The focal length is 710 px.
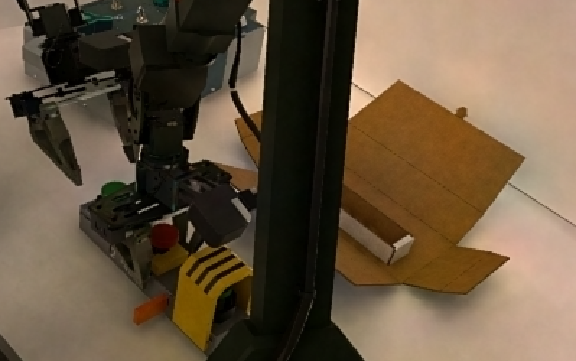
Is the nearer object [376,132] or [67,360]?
[67,360]

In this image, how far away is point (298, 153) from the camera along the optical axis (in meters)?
0.36

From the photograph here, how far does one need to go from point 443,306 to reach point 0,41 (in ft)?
2.60

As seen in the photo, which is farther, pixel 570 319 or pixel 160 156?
pixel 570 319

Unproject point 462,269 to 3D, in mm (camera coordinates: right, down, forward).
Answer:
(216, 110, 869)

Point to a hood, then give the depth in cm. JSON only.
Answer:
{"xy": [205, 279], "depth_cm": 67.7}

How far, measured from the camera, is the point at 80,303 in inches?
29.37

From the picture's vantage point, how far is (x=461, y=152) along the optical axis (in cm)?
101.7

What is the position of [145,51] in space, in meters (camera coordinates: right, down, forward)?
(-0.111, -0.101, 0.555)

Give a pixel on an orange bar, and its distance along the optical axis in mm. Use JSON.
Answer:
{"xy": [142, 311], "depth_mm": 714}

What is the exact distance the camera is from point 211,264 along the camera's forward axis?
686 mm

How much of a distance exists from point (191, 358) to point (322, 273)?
0.38 metres

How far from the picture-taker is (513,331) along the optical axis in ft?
2.75

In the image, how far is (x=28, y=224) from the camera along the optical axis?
0.82m

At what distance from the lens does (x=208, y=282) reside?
67.5cm

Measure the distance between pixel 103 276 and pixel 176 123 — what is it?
0.22 meters

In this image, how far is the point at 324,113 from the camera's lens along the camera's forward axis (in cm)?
34.3

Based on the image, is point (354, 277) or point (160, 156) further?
point (354, 277)

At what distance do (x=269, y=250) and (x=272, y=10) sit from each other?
121 millimetres
